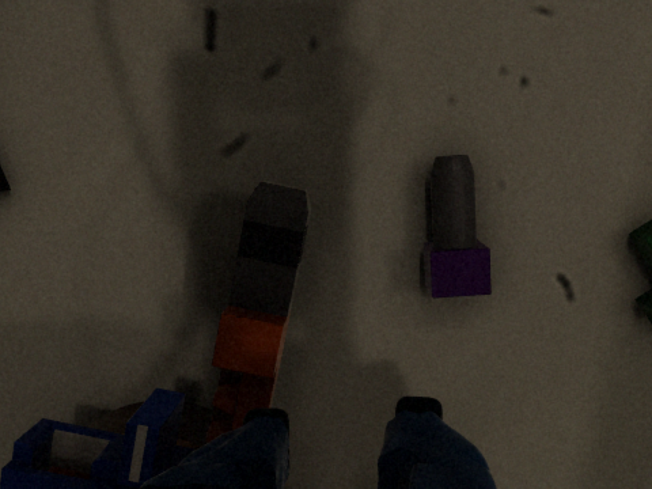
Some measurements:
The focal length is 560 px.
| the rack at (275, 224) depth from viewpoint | 164 millimeters |
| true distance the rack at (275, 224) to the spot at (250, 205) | 9 millimeters |
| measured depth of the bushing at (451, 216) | 185 millimeters |
